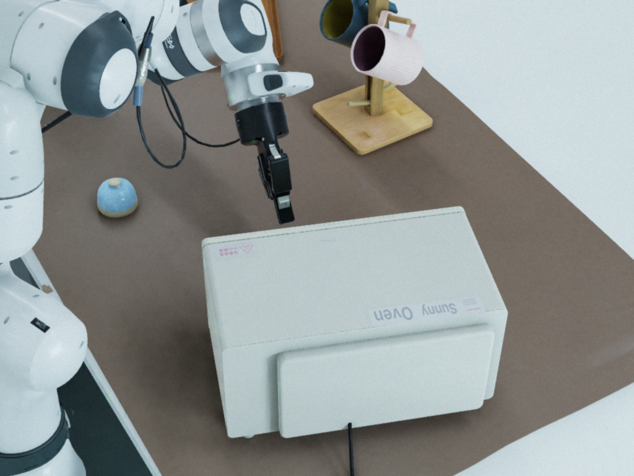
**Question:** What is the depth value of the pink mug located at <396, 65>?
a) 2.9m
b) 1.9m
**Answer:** b)

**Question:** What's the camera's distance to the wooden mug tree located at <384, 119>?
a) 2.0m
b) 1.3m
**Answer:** a)

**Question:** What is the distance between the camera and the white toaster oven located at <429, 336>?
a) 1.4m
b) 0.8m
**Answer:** a)

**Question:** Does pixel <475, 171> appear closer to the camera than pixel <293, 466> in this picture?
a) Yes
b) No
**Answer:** b)

